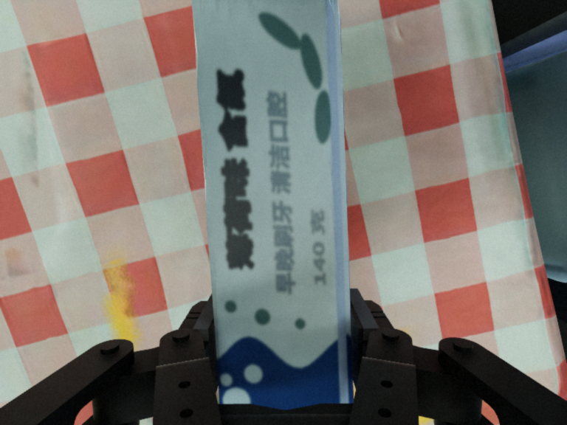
- sensor-to-surface at x=476, y=339 distance (cm): 27.9
- depth at the surface at x=513, y=133 (cm): 26.0
- 3D distance between the surface at x=375, y=197 and the surface at x=150, y=192 (cm): 16.0
- d(the surface at x=195, y=149, the surface at x=480, y=264) (cm): 22.5
- camera-to-surface at x=480, y=264 distance (cm): 27.0
- 3D distance between the surface at x=476, y=339 and the surface at x=6, y=232 (cm): 35.5
